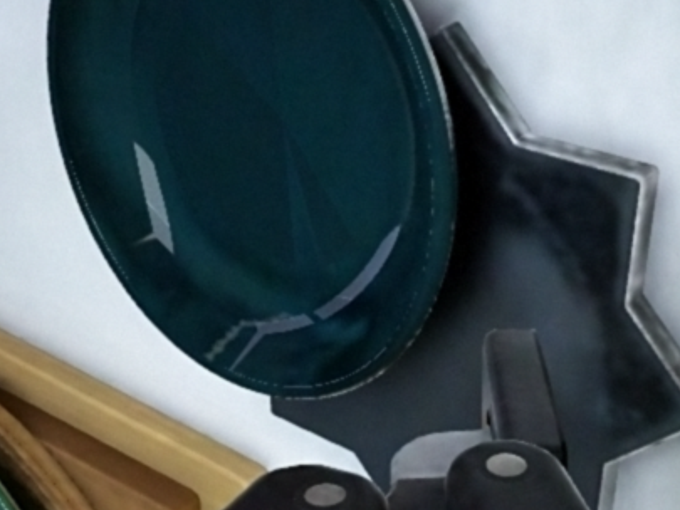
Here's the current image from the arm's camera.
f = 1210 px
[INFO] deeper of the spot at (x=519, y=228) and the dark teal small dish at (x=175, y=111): the dark teal small dish at (x=175, y=111)
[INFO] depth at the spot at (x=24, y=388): 42.1 cm
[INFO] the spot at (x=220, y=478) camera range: 37.0 cm
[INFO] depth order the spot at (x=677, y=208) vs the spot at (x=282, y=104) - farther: the spot at (x=282, y=104)
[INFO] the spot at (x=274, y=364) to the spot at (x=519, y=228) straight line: 7.3 cm
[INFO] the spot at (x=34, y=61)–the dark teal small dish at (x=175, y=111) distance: 7.4 cm
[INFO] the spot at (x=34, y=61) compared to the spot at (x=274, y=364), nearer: the spot at (x=274, y=364)
